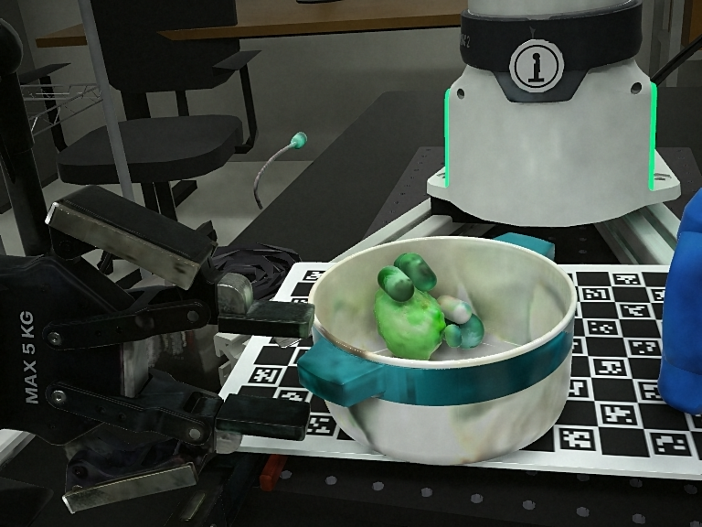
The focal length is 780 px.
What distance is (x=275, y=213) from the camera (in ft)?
2.667

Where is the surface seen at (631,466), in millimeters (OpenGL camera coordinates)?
(121, -88, -337)

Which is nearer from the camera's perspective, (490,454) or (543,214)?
(490,454)

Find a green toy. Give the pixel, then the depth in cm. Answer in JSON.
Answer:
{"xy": [420, 328], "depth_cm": 39.8}

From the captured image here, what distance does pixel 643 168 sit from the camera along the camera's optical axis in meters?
0.547

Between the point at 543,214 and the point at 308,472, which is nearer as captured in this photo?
the point at 308,472

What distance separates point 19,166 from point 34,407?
0.737 feet

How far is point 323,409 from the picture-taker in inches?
15.44

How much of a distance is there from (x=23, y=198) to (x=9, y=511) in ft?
0.650

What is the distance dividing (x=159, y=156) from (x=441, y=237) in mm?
1748

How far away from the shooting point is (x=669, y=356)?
347mm

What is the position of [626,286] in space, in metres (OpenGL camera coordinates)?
(0.170, -0.014, -0.480)

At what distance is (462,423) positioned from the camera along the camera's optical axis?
12.83 inches

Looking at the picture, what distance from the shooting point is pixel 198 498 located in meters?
0.357

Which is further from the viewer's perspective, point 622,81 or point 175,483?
point 622,81

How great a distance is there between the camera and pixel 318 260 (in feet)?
2.288

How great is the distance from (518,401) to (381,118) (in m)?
0.851

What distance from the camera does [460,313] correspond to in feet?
1.336
